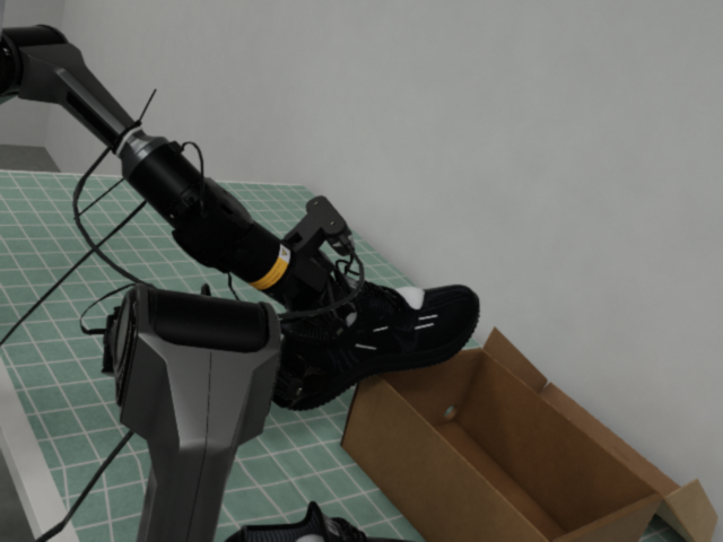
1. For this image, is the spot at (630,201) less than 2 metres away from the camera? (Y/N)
Y
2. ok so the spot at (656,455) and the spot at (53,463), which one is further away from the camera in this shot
The spot at (656,455)
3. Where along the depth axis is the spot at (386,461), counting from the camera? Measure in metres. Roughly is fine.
1.0 metres
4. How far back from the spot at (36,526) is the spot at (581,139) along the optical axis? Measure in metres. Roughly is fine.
0.5 metres
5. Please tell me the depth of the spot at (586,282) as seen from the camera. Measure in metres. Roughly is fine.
1.3 metres
